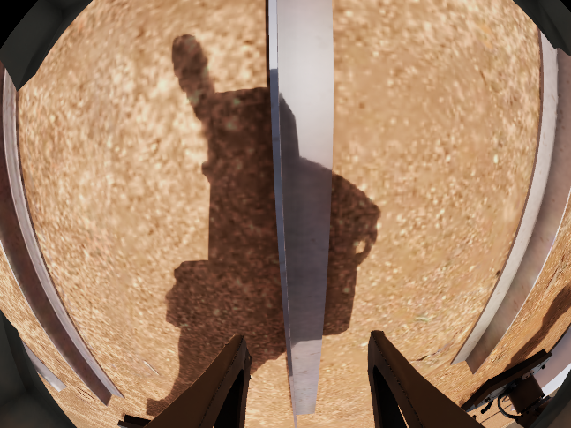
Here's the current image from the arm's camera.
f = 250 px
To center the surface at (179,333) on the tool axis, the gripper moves 8.9 cm left and 4.8 cm down.
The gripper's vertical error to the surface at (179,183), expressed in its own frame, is 5.8 cm up.
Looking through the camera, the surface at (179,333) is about 15.3 cm away.
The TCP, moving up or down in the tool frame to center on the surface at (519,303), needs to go 2.9 cm down.
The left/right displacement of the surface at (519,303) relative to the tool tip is 17.8 cm right.
